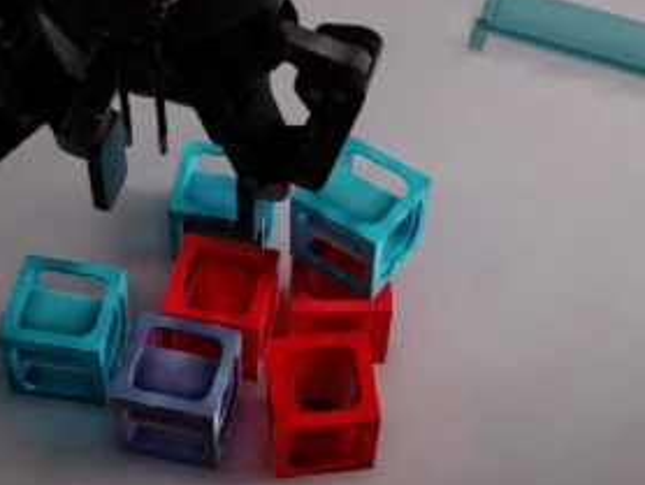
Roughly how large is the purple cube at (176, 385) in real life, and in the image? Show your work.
Actual span ≈ 6.3 cm
Opposite edges: (161, 459), (190, 320)
Span in pixels = √((190 − 161)² + (459 − 320)²) = 142 px
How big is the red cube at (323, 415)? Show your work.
Actual span ≈ 6.2 cm
Opposite edges: (316, 336), (329, 473)
Span in pixels = √((329 − 316)² + (473 − 336)²) = 138 px
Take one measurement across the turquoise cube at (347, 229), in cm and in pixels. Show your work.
Actual span ≈ 6.0 cm
Opposite edges: (323, 273), (389, 157)
Span in pixels = √((389 − 323)² + (273 − 157)²) = 133 px
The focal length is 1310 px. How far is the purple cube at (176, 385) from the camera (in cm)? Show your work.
Depth = focal length × actual span / span in pixels = 1310 × 6.3 / 142 = 58.1 cm
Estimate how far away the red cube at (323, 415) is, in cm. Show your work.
Depth = focal length × actual span / span in pixels = 1310 × 6.2 / 138 = 58.9 cm
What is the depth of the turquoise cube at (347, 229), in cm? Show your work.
Depth = focal length × actual span / span in pixels = 1310 × 6.0 / 133 = 59.1 cm
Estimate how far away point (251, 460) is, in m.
0.583
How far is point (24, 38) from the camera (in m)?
0.451
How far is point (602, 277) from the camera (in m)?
0.660
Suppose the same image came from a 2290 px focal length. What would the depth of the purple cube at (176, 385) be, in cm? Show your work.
Depth = focal length × actual span / span in pixels = 2290 × 6.3 / 142 = 101.6 cm
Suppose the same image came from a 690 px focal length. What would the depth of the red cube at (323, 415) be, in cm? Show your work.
Depth = focal length × actual span / span in pixels = 690 × 6.2 / 138 = 31.0 cm
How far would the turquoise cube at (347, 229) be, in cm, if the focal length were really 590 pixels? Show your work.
Depth = focal length × actual span / span in pixels = 590 × 6.0 / 133 = 26.6 cm
